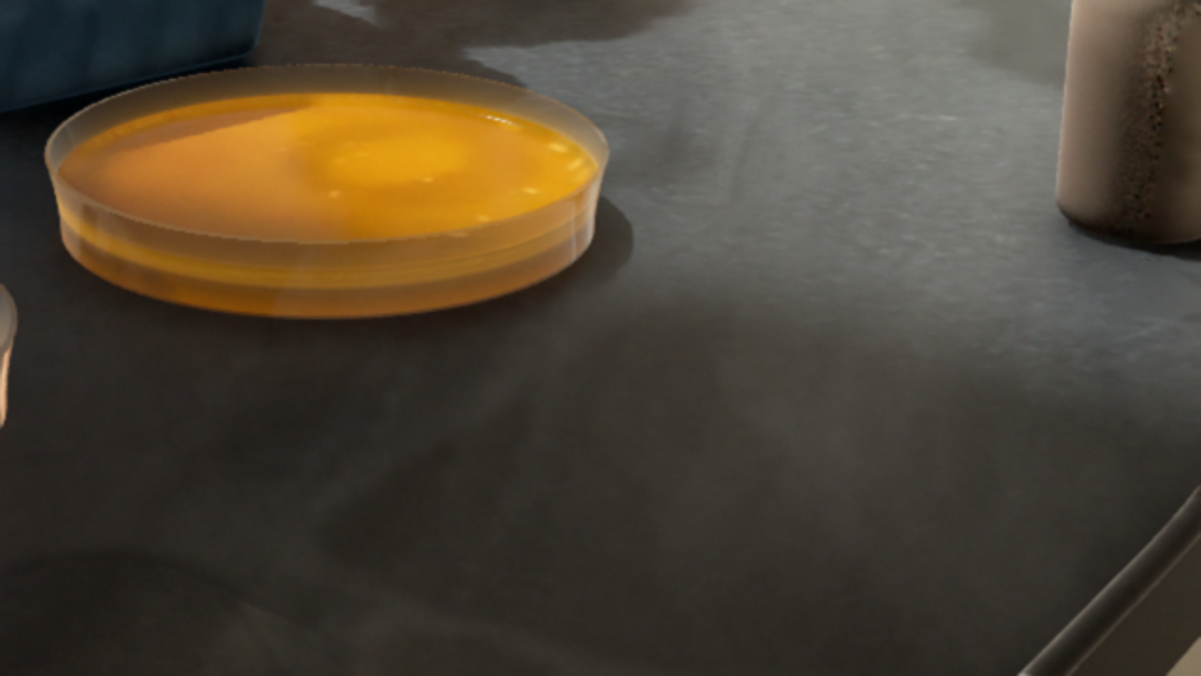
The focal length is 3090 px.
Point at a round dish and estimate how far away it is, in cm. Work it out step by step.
Location: (226, 201)
Opposite edges: (54, 191), (598, 191)
Apparent size = 598 - 54 = 544 px
True size ≈ 10.4 cm
Depth = focal length * true size / apparent size = 3090 * 10.4 / 544 = 59.1 cm
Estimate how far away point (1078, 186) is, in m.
0.629
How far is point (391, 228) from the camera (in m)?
0.601
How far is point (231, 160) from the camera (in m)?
0.636
